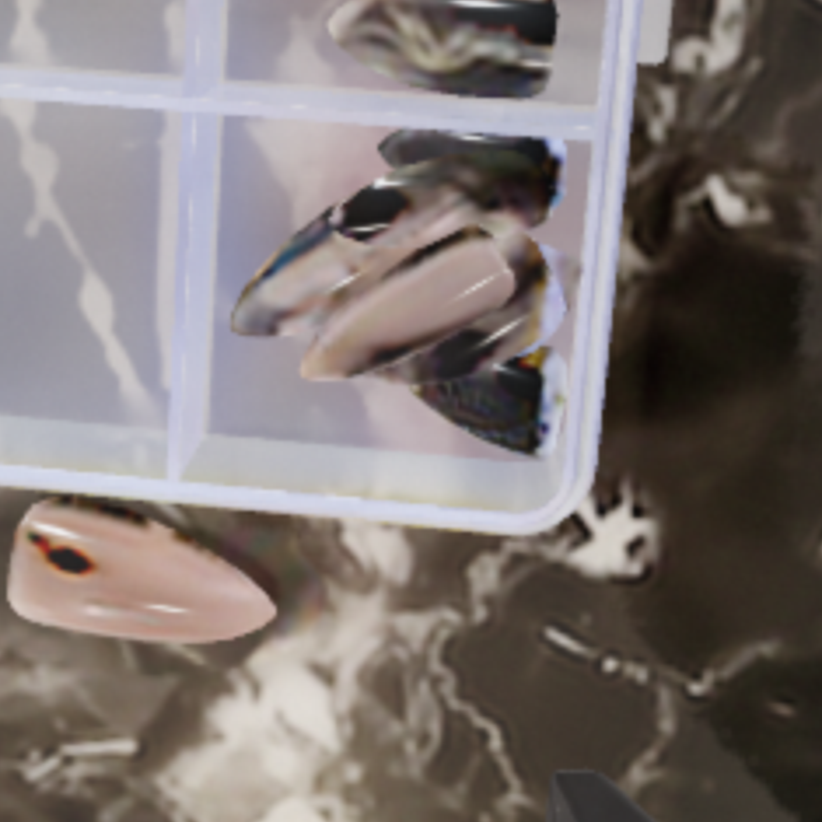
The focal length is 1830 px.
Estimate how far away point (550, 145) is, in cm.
15.7
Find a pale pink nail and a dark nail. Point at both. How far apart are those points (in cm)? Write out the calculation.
Pale pink nail: at (180, 599), depth: about 17.2 cm
Dark nail: at (477, 400), depth: about 16.2 cm
Gap across the image: about 3.3 cm
Depth gap = 17.2 - 16.2 = 1.0 cm
Total distance = sqrt(gap across the image^2 + depth gap^2) = sqrt(3.3^2 + 1.0^2) = 3.4 cm
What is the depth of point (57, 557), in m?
0.173
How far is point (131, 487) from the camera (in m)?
0.155
